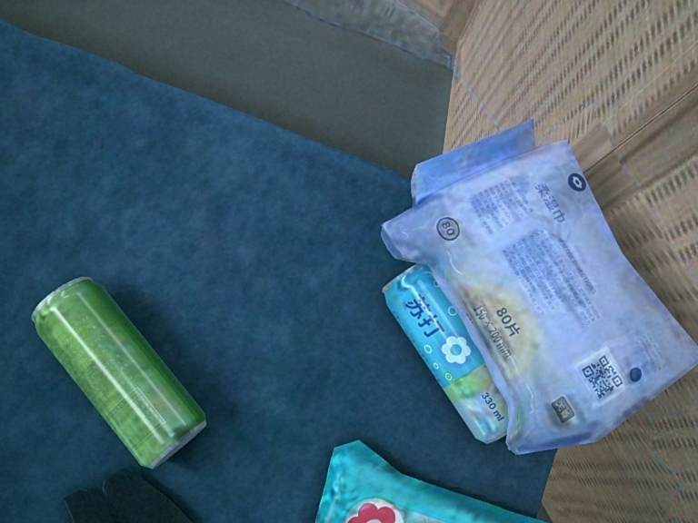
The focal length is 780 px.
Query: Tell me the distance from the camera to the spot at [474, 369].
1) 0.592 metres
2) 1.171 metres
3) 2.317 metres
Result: 1
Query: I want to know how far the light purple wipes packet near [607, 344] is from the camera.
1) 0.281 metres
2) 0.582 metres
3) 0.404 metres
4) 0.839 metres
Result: 2
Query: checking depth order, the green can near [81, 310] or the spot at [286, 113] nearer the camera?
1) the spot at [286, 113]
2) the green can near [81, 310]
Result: 2
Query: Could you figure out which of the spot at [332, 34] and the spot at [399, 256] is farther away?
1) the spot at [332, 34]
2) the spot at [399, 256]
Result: 1
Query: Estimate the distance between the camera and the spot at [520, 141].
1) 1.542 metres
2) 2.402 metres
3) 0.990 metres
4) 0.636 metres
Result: 4
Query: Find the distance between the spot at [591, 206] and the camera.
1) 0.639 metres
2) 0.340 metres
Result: 1
